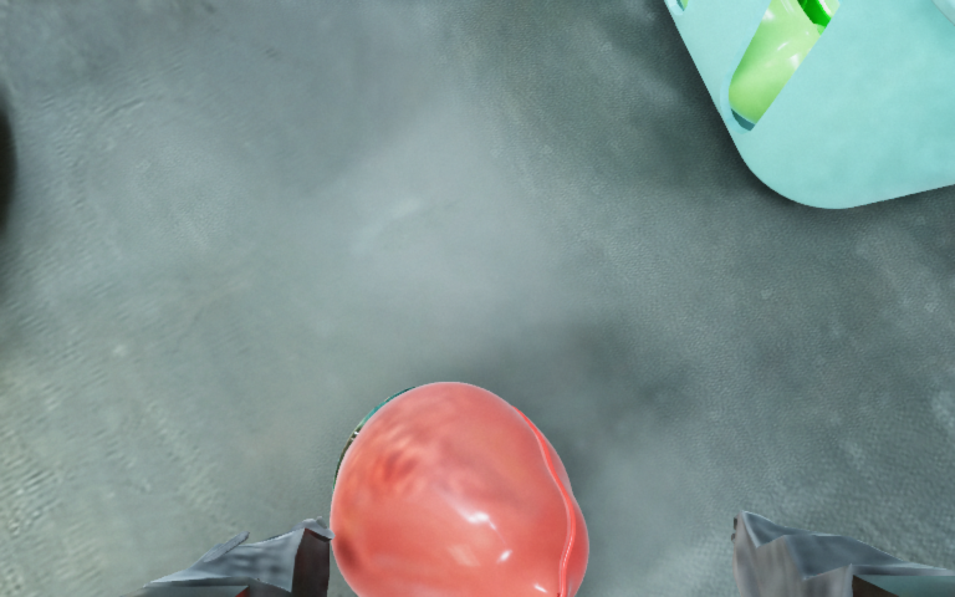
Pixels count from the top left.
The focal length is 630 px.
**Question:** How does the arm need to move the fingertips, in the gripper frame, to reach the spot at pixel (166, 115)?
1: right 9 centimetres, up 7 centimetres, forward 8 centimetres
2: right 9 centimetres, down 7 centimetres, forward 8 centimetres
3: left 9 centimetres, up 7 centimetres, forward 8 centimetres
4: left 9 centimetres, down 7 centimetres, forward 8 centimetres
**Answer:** 3

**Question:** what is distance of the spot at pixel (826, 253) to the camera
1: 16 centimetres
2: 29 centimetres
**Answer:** 1

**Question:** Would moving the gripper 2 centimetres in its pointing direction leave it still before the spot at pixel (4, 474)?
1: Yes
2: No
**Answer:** 1

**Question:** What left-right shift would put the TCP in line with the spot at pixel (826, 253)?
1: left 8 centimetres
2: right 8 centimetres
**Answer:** 2

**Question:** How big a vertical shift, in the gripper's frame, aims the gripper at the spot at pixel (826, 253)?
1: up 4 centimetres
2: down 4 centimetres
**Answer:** 1

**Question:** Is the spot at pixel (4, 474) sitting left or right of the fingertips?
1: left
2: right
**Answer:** 1

